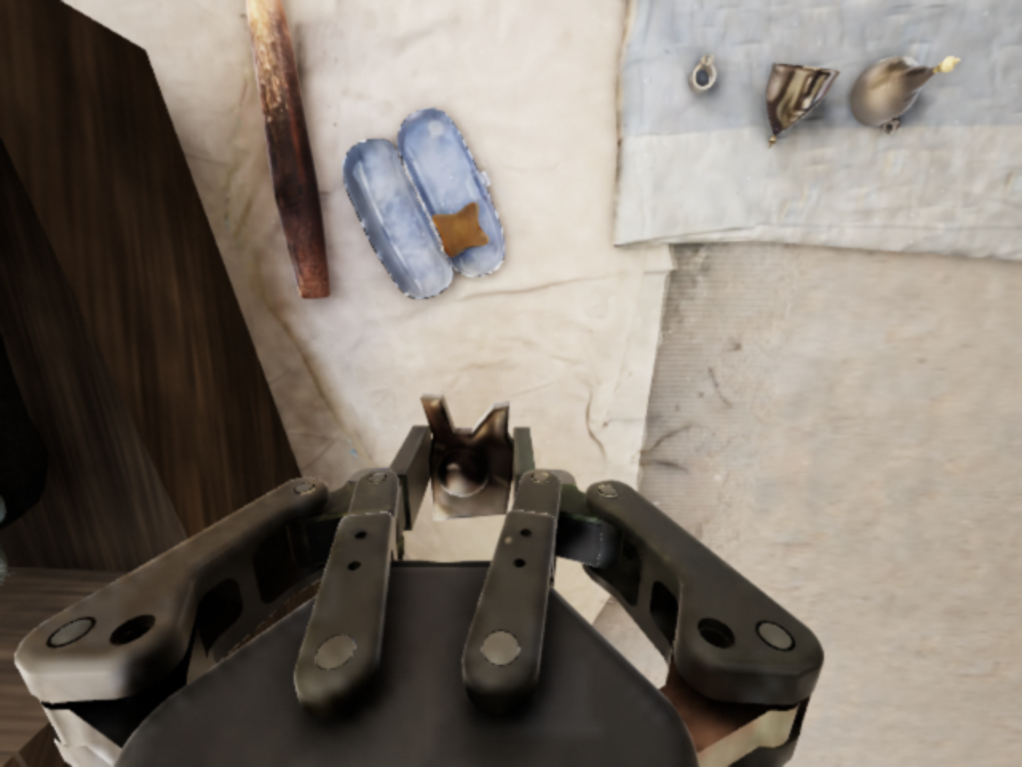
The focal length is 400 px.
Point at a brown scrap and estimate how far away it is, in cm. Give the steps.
Pixel: (459, 235)
Endpoints: (440, 236), (479, 223)
Size in the image = sqrt((479 - 440)^2 + (236 - 223)^2) = 41 px
True size ≈ 4.1 cm
Depth = focal length * true size / size in the image = 400 * 4.1 / 41 = 40.0 cm
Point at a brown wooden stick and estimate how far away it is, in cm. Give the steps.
Pixel: (277, 117)
Endpoints: (268, 152), (309, 145)
Size in the image = sqrt((309 - 268)^2 + (152 - 145)^2) = 42 px
True size ≈ 3.7 cm
Depth = focal length * true size / size in the image = 400 * 3.7 / 42 = 35.2 cm
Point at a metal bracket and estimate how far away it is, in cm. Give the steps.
Pixel: (486, 457)
Endpoints: (429, 457), (512, 450)
Size in the image = sqrt((512 - 429)^2 + (457 - 450)^2) = 83 px
True size ≈ 3.2 cm
Depth = focal length * true size / size in the image = 400 * 3.2 / 83 = 15.4 cm
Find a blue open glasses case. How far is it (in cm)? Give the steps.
Pixel: (425, 267)
Endpoints: (365, 232), (488, 175)
Size in the image = sqrt((488 - 365)^2 + (232 - 175)^2) = 136 px
True size ≈ 13.1 cm
Depth = focal length * true size / size in the image = 400 * 13.1 / 136 = 38.5 cm
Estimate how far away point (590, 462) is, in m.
0.48
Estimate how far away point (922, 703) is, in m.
0.56
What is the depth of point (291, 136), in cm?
37.0
